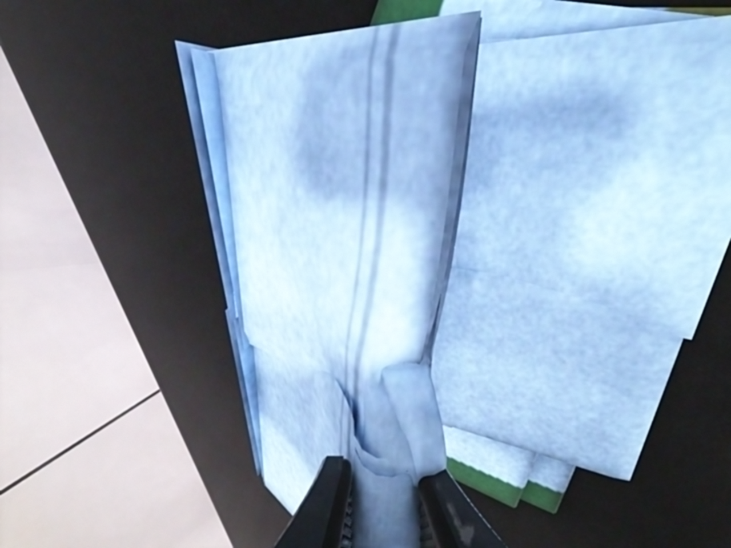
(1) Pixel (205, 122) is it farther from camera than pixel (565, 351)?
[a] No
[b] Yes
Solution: a
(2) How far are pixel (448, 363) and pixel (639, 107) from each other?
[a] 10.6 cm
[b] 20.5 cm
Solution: a
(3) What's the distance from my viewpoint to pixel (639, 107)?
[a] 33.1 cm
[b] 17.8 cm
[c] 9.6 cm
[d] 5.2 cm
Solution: c
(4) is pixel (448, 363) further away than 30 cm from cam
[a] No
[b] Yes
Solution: a
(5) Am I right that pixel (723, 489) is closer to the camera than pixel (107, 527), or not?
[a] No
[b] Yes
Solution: b
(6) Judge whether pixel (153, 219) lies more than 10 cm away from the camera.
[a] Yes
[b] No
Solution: a
